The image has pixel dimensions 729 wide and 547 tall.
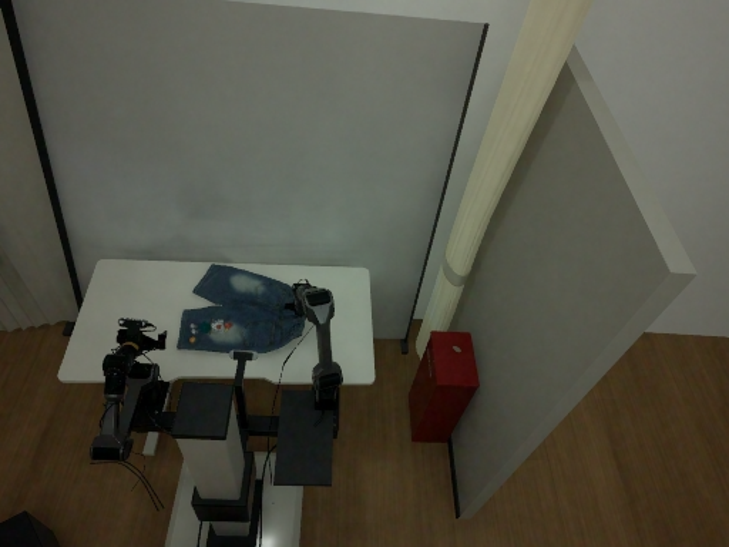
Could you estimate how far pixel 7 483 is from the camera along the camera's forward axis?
238.6 centimetres

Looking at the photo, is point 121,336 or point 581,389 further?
point 121,336

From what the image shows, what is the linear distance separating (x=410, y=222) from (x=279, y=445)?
1.09 metres

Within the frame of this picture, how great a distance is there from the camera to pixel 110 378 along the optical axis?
4.956 ft

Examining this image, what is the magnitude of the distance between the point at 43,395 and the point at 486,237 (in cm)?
233.3

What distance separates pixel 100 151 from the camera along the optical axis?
1.95 m

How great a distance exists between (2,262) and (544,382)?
8.062 feet

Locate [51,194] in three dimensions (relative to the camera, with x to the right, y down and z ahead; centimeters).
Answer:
(-123.1, -31.1, 206.8)

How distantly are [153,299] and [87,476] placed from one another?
3.096ft

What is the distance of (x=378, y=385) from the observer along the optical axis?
2905 mm

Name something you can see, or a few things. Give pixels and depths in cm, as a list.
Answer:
- blue denim pants (252,295): 229.2 cm

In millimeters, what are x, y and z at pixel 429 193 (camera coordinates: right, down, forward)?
(270, -335, 2188)

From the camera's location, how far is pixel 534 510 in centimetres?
256.1

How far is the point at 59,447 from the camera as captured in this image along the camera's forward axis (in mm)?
2509

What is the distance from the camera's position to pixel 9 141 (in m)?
2.05

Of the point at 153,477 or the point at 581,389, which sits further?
the point at 153,477

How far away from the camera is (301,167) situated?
2.05 m

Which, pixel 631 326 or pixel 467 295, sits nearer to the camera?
pixel 631 326
